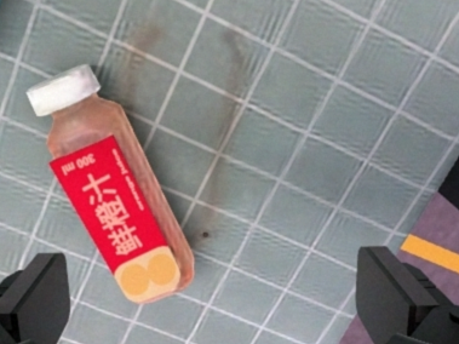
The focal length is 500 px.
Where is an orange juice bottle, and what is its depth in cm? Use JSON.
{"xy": [114, 181], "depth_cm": 29.7}
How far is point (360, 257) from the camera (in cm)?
14.2
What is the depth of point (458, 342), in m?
0.09
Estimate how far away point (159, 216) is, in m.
0.31
